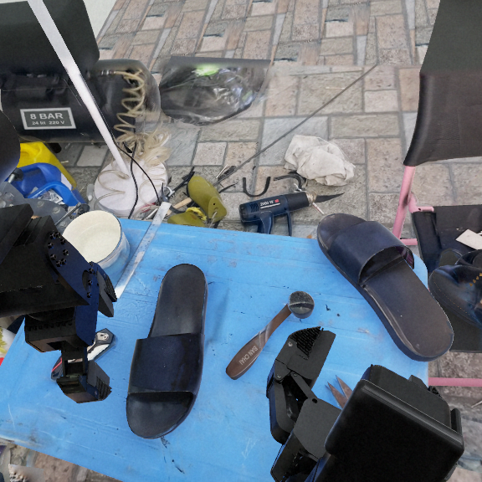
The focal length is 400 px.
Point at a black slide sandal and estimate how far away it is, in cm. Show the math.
Pixel: (373, 262)
Edges: (336, 213), (446, 352)
Apparent size = sqrt((446 - 336)**2 + (352 - 213)**2) = 177 px
Actual size ~ 28.0 cm
Depth = focal length * actual size / apparent size = 400 * 28.0 / 177 = 63.3 cm
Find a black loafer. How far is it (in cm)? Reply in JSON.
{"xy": [450, 284], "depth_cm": 75.3}
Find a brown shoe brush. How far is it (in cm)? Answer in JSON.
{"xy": [237, 366], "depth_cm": 62.2}
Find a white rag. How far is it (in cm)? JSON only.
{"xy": [335, 170], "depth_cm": 136.8}
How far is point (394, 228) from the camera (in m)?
1.000
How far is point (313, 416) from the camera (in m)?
0.287
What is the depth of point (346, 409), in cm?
19.2
